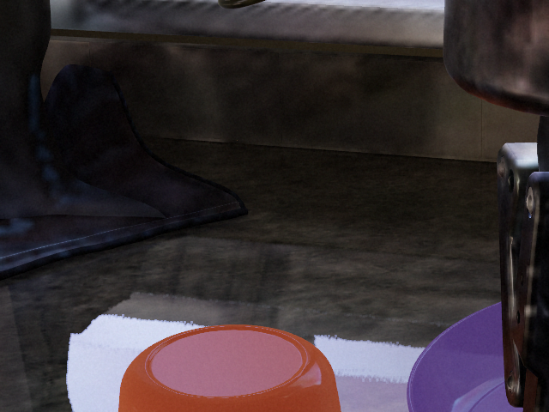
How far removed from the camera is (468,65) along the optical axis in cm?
32.8

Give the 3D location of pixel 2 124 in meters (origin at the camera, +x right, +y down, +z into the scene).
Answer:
(-0.115, -0.035, 0.768)

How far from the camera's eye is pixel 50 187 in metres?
0.788

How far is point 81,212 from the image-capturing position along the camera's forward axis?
31.39 inches

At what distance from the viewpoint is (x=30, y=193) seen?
0.785m

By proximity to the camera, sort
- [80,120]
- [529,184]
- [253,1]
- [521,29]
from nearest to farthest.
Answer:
[253,1]
[521,29]
[529,184]
[80,120]

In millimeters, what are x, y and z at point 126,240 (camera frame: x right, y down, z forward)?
(-64, 15, 786)

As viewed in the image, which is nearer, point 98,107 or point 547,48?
point 547,48

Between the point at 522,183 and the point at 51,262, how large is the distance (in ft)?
1.318

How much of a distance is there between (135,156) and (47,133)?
0.198ft

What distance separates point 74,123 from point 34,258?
0.074 m

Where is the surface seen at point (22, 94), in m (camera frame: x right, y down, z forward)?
(-0.106, -0.047, 0.763)

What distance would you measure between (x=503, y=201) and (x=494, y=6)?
98mm

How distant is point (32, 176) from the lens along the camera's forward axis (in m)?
0.781

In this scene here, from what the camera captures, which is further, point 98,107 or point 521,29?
point 98,107

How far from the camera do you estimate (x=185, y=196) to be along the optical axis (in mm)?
816

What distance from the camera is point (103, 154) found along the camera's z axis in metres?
0.821

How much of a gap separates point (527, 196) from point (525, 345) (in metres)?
0.031

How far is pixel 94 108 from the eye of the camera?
2.698ft

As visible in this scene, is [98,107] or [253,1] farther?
[98,107]

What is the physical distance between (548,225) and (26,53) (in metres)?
0.432

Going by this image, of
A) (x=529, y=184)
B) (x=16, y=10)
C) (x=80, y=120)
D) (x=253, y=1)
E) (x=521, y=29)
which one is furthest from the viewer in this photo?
(x=80, y=120)

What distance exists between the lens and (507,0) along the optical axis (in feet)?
1.038
